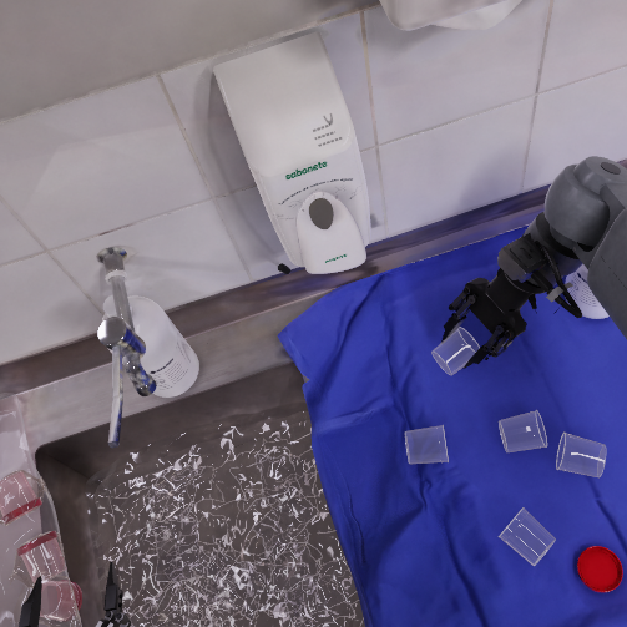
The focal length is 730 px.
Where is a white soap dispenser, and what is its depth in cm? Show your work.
Position in the image: (273, 116)
Endpoints: (254, 177), (356, 141)
Apparent size = √((356 − 254)² + (177 − 141)²) = 108 px
True size ≈ 10.2 cm
Depth = focal length × true size ÷ apparent size = 730 × 10.2 ÷ 108 = 68.9 cm
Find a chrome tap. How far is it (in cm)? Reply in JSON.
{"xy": [125, 344], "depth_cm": 80.3}
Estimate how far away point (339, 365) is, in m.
1.078
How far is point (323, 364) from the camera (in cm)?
108.2
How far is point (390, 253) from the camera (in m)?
1.105
